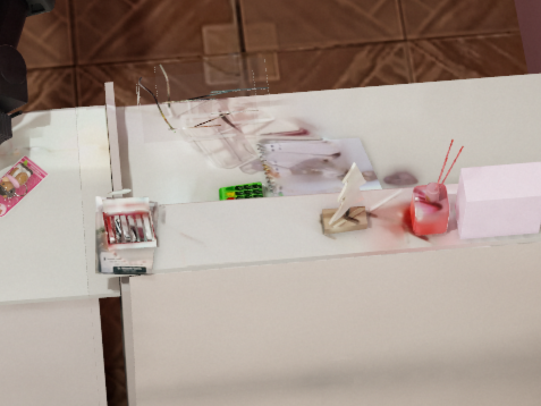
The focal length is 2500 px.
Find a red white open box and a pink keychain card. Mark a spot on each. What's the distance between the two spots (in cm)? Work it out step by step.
Red white open box: at (112, 206), depth: about 435.6 cm
Pink keychain card: at (15, 191), depth: about 451.7 cm
Gap across the image: about 18.6 cm
Depth gap = 451.7 - 435.6 = 16.1 cm
Total distance = sqrt(gap across the image^2 + depth gap^2) = sqrt(18.6^2 + 16.1^2) = 24.6 cm
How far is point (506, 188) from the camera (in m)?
4.274
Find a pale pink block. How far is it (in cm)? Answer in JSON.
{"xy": [501, 194], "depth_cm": 426.8}
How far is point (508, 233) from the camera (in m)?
4.370
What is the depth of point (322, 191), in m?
4.534
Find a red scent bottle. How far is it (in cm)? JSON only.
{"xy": [429, 221], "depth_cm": 433.1}
